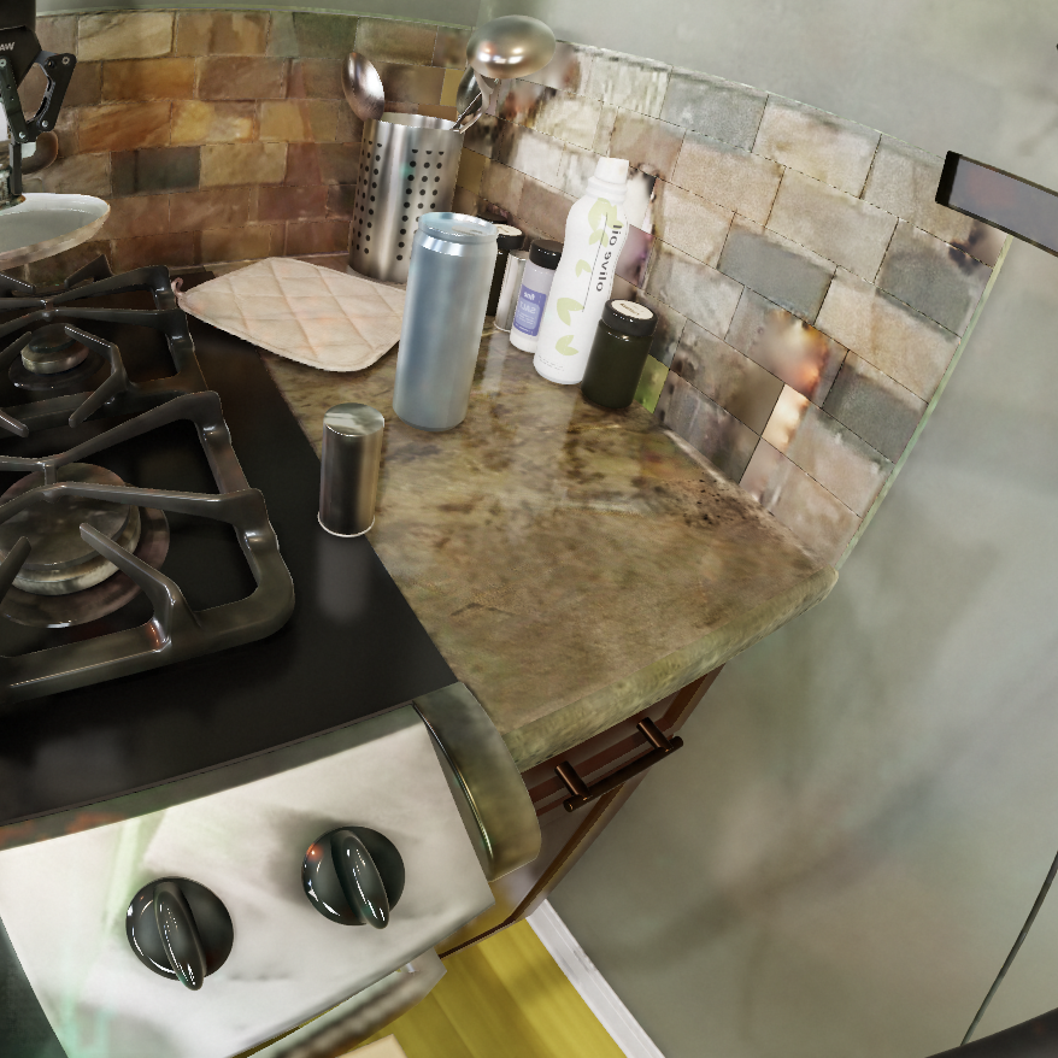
Checking: how far is the stove knob seen at column 366, row 871 from my camera right now?
Options: 41 cm | 24 cm
24 cm
The length of the can is what?
Options: 139 cm | 67 cm | 16 cm | 33 cm
16 cm
From this vantage point, how far off is the can?
Options: 12 cm | 44 cm | 18 cm | 28 cm
44 cm
How broad is the can?
Options: 4 cm | 3 cm | 8 cm | 6 cm
6 cm
Tell me the distance from the viewpoint to the ladle.
Options: 52 cm | 35 cm
52 cm
